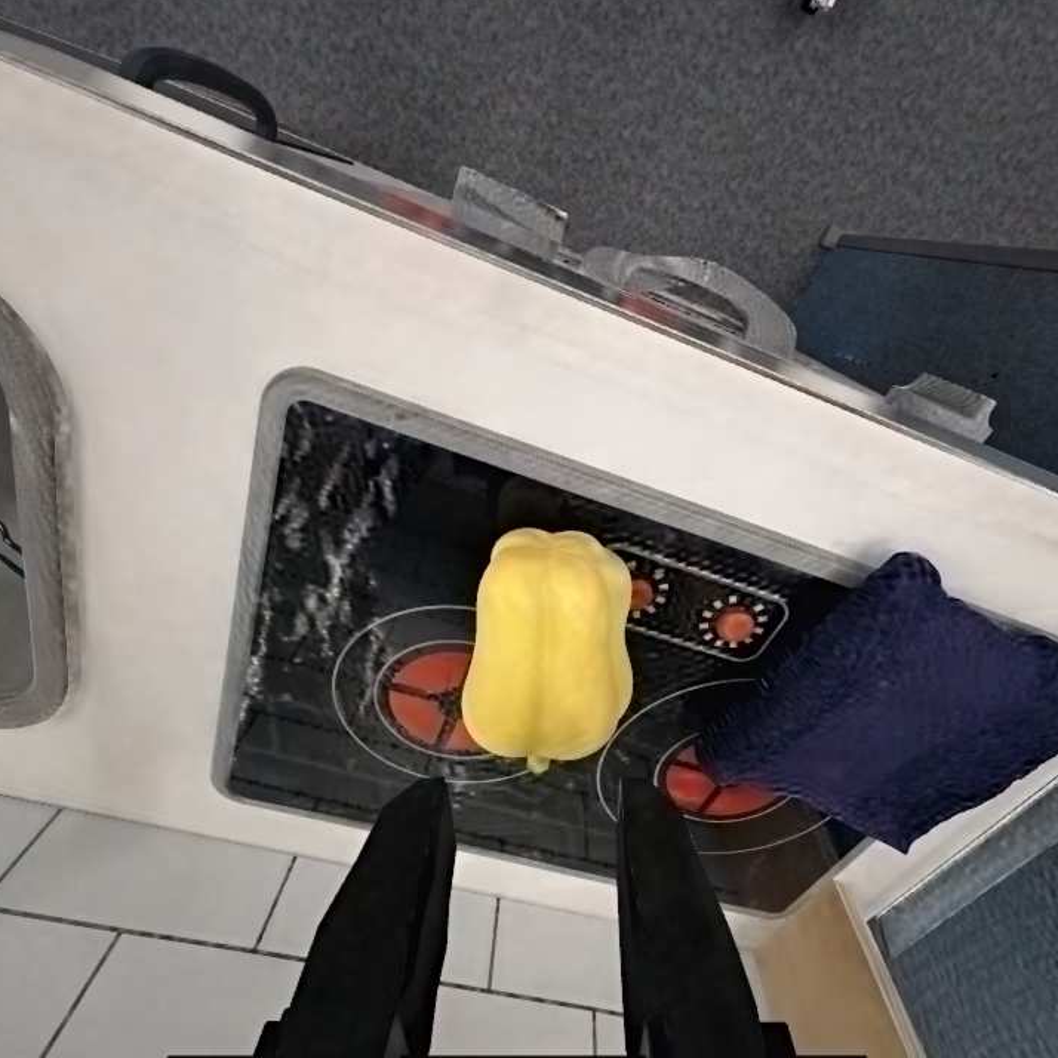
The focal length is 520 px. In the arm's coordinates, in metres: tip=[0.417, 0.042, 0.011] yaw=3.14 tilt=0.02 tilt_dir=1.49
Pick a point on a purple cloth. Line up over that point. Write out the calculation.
Purple cloth: at (957, 713)
Going straight down, the gripper lands at: (538, 707)
Error right in the picture ≈ 0.130 m
Error up in the picture ≈ -0.027 m
Picture right, in the arm's axes = (cos(yaw), sin(yaw)) = (cos(3.14), sin(3.14)) = (-1.000, 0.002)
Picture up, in the arm's axes = (-sin(yaw), cos(yaw)) = (-0.002, -1.000)
Move = error right * picture right + error up * picture up = 0.130 * (-1.000, 0.002) + (-0.027) * (-0.002, -1.000) = (-0.130, 0.027) m
New position = tip + move = (0.417, 0.042) + (-0.130, 0.027) = (0.287, 0.069) m
Distance to move = sqrt((-0.130)^2 + 0.027^2) = 0.133 m
Lined up before moving (within 0.02 m)? 0.133 >= 0.02, so no
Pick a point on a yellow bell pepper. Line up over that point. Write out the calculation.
Yellow bell pepper: at (566, 596)
Going straight down, the gripper lands at: (538, 707)
Error right in the picture ≈ 0.007 m
Error up in the picture ≈ 0.030 m
Picture right, in the arm's axes = (cos(yaw), sin(yaw)) = (cos(3.14), sin(3.14)) = (-1.000, 0.002)
Picture up, in the arm's axes = (-sin(yaw), cos(yaw)) = (-0.002, -1.000)
Move = error right * picture right + error up * picture up = 0.007 * (-1.000, 0.002) + 0.030 * (-0.002, -1.000) = (-0.007, -0.030) m
New position = tip + move = (0.417, 0.042) + (-0.007, -0.030) = (0.410, 0.012) m
Distance to move = sqrt((-0.007)^2 + (-0.030)^2) = 0.031 m
Lined up before moving (within 0.02 m)? 0.031 >= 0.02, so no
